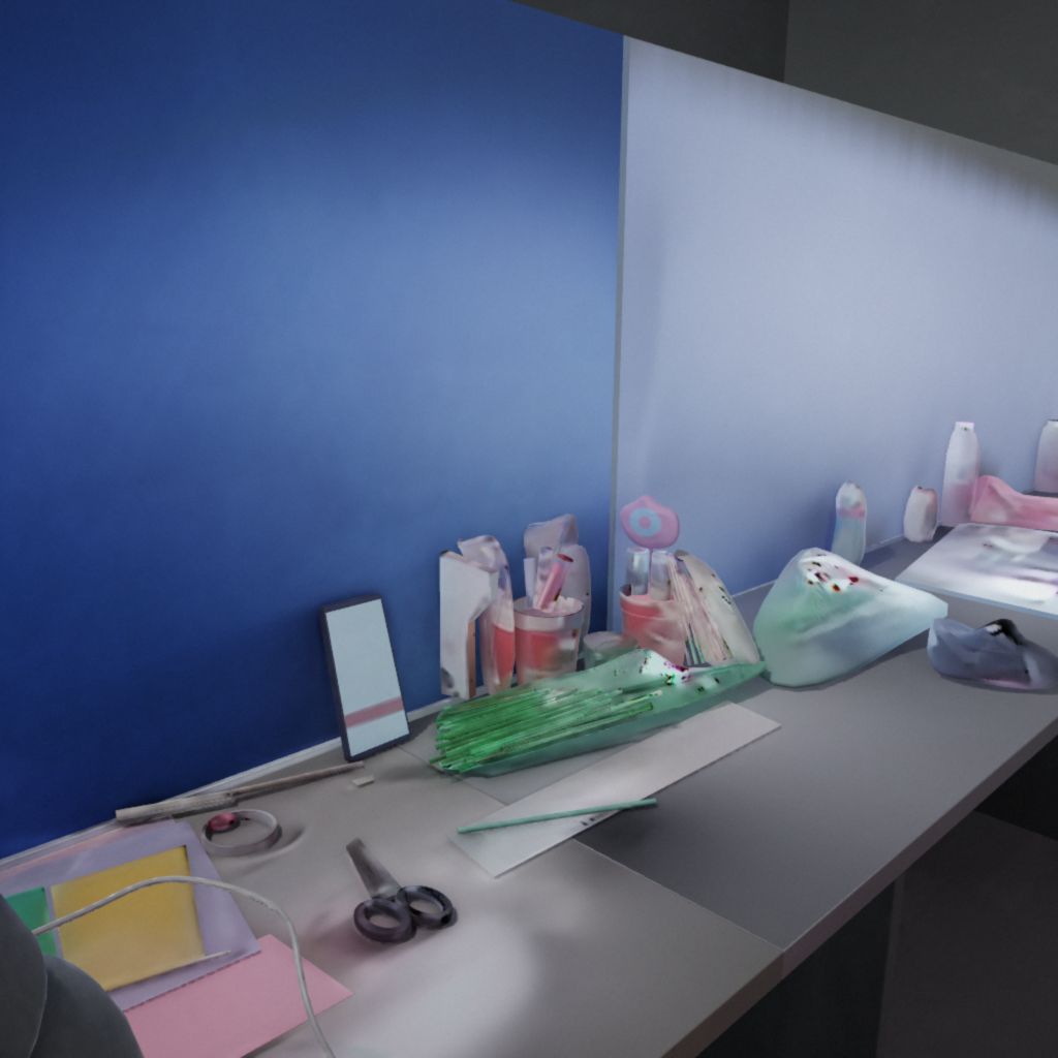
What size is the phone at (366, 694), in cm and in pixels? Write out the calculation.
Physical span: about 16.0 cm
Edges: (347, 600), (378, 750)
Apparent span = sqrt((378 - 347)^2 + (750 - 600)^2) = 153 px
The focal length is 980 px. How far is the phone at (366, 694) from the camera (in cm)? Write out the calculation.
Depth = focal length * physical span / apparent span = 980 * 16.0 / 153 = 102.5 cm
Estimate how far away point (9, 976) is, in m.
0.198
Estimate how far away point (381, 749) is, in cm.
101.1
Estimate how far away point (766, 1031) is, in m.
1.278
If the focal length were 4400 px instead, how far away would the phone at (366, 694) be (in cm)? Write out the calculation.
Depth = focal length * physical span / apparent span = 4400 * 16.0 / 153 = 460.1 cm
